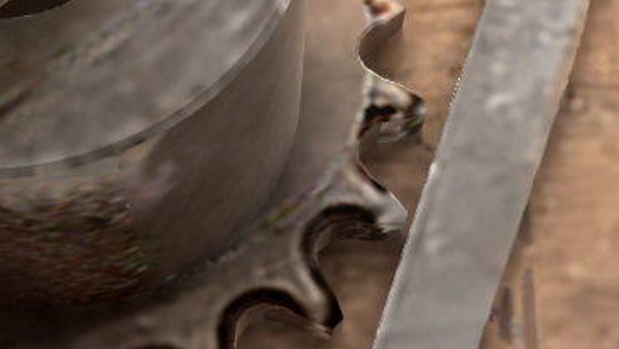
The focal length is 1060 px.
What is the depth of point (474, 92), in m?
0.231
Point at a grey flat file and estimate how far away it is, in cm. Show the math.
Location: (486, 168)
Endpoints: (404, 245), (501, 277)
Size in pixels = sqrt((501 - 404)^2 + (277 - 245)^2) = 102 px
Physical size: about 2.1 cm
Distance from the camera = focal length * physical size / size in pixels = 1060 * 2.1 / 102 = 21.8 cm
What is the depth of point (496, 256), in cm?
21.7
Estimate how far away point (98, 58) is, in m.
0.162
